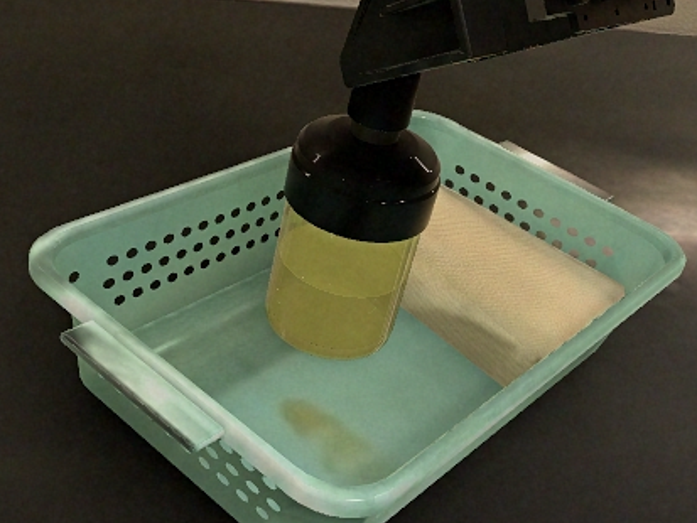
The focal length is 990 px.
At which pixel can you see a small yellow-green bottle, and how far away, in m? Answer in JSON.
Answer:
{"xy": [306, 302], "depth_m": 0.434}

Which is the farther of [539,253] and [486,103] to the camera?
[486,103]

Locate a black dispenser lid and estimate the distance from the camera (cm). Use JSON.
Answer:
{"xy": [397, 174], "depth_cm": 40.3}

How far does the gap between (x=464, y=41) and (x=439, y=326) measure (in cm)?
19.7

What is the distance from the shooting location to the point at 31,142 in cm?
56.3

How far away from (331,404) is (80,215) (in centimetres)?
17.9

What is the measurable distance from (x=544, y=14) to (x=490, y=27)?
0.017 metres

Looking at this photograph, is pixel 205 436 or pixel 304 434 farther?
pixel 304 434

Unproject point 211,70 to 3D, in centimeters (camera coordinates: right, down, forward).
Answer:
(-9.7, -13.6, 70.0)

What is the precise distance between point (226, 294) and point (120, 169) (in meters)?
0.129

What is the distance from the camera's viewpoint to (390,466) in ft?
1.330

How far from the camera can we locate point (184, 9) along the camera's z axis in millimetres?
788

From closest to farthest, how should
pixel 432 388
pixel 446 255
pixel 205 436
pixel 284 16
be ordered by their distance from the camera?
1. pixel 205 436
2. pixel 432 388
3. pixel 446 255
4. pixel 284 16

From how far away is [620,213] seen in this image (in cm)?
51.0

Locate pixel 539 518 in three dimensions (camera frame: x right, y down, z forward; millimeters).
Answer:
(76, 103, 405)

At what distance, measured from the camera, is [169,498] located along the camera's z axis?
0.370m

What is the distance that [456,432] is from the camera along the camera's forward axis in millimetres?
343

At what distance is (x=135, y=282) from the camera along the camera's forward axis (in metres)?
0.431

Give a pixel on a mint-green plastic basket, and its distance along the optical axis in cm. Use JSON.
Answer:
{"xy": [220, 397], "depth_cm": 41.6}

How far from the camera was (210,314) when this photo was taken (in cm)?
46.1
